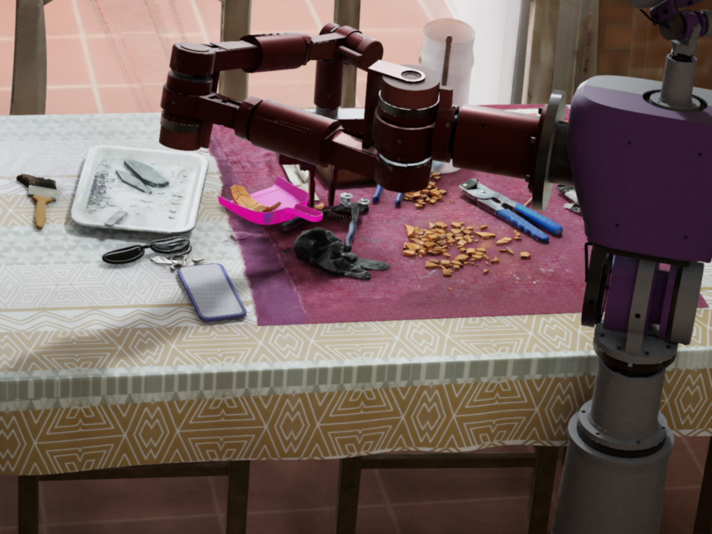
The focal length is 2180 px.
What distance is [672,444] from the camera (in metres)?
3.29

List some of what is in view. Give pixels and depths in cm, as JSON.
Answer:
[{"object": "blue-handled wheeled nippers", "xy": [350, 208], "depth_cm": 374.8}, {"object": "black rubber glove", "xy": [320, 249], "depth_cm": 359.2}, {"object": "phone", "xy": [216, 298], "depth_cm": 345.0}, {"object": "pink dustpan", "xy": [285, 193], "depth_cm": 379.5}]

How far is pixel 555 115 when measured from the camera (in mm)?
3059

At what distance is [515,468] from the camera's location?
4.49m

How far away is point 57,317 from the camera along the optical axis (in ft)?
11.10

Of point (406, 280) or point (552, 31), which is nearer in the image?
point (406, 280)

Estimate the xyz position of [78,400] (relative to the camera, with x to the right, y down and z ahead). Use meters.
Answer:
(-0.413, 0.199, 3.252)

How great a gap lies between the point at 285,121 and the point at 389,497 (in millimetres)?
1319

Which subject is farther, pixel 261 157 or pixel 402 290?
pixel 261 157

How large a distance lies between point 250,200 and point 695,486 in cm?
127.4

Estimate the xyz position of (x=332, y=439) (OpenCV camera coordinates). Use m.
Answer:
(-0.036, 0.266, 3.371)

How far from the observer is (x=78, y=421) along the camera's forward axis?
3268 mm

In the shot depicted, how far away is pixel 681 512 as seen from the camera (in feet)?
14.41

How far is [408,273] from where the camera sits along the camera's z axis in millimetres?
3587

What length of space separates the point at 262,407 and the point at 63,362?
12.18 inches

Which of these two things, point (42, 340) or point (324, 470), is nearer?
point (42, 340)

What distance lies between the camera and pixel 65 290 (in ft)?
11.34

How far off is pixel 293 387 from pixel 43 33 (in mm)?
1080
